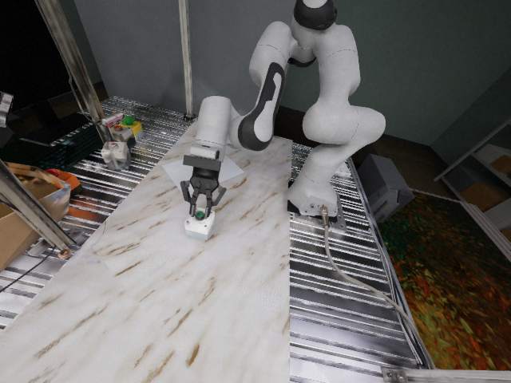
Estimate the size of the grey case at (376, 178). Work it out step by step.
Real size ≈ 32.2 cm
Edge pixels: (364, 160), (397, 211)
Size in pixels = √((397 - 364)² + (211 - 160)²) = 61 px
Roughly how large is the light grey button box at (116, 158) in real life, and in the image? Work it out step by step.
Real size ≈ 10.4 cm
Edge pixels: (116, 142), (116, 168)
Size in pixels = 168 - 142 = 26 px
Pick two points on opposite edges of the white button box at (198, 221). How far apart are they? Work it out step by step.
Real size ≈ 9.2 cm
Edge pixels: (195, 236), (202, 208)
Size in pixels = √((202 - 195)² + (236 - 208)²) = 29 px
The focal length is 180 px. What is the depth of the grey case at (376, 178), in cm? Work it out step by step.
Depth = focal length × real size / size in pixels = 180 × 32.2 / 61 = 95.0 cm
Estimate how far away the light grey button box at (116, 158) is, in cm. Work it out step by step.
Depth = focal length × real size / size in pixels = 180 × 10.4 / 26 = 72.0 cm
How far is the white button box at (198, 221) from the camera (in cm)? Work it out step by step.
Depth = focal length × real size / size in pixels = 180 × 9.2 / 29 = 57.1 cm
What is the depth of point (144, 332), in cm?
41.9
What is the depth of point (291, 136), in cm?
134.6
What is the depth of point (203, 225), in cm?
54.2
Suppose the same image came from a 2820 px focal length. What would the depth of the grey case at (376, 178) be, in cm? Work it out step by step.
Depth = focal length × real size / size in pixels = 2820 × 32.2 / 61 = 1488.6 cm
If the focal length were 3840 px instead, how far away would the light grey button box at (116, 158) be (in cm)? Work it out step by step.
Depth = focal length × real size / size in pixels = 3840 × 10.4 / 26 = 1536.0 cm
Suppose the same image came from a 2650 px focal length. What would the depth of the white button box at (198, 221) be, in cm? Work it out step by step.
Depth = focal length × real size / size in pixels = 2650 × 9.2 / 29 = 840.7 cm
